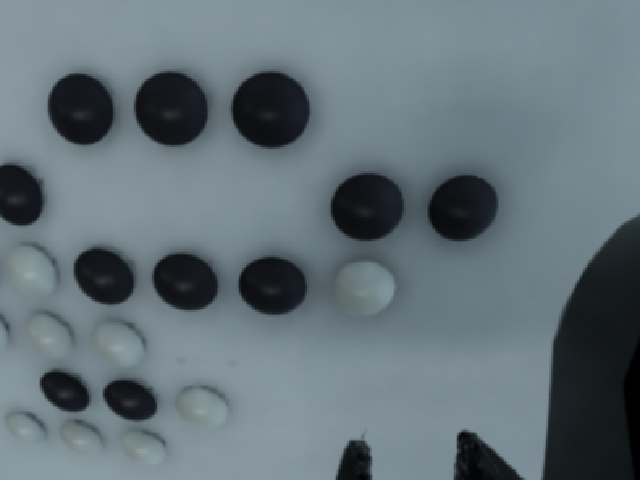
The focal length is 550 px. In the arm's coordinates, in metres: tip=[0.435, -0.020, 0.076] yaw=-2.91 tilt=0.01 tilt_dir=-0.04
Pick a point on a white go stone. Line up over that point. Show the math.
White go stone: at (367, 283)
Spot straight below the gripper: (390, 336)
Gap right in the image ≈ -0.008 m
Gap up in the image ≈ 0.021 m
Image right, in the arm's axes = (cos(yaw), sin(yaw)) = (cos(-2.91), sin(-2.91)) = (-0.973, -0.230)
Image up, in the arm's axes = (-sin(yaw), cos(yaw)) = (0.230, -0.973)
Move = gap right * image right + gap up * image up = -0.008 * (-0.973, -0.230) + 0.021 * (0.230, -0.973) = (0.013, -0.019) m
New position = tip + move = (0.435, -0.020) + (0.013, -0.019) = (0.448, -0.039) m
Length of the move = sqrt(0.013^2 + (-0.019)^2) = 0.023 m
Lined up to begin with (within 0.02 m)? 0.023 >= 0.02, so no
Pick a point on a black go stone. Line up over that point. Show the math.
Black go stone: at (128, 398)
Spot straight below the gripper: (390, 336)
Gap right in the image ≈ -0.081 m
Gap up in the image ≈ -0.024 m
Image right, in the arm's axes = (cos(yaw), sin(yaw)) = (cos(-2.91), sin(-2.91)) = (-0.973, -0.230)
Image up, in the arm's axes = (-sin(yaw), cos(yaw)) = (0.230, -0.973)
Move = gap right * image right + gap up * image up = -0.081 * (-0.973, -0.230) + (-0.024) * (0.230, -0.973) = (0.073, 0.042) m
New position = tip + move = (0.435, -0.020) + (0.073, 0.042) = (0.508, 0.022) m
Length of the move = sqrt(0.073^2 + 0.042^2) = 0.084 m
Lined up to begin with (within 0.02 m)? 0.084 >= 0.02, so no
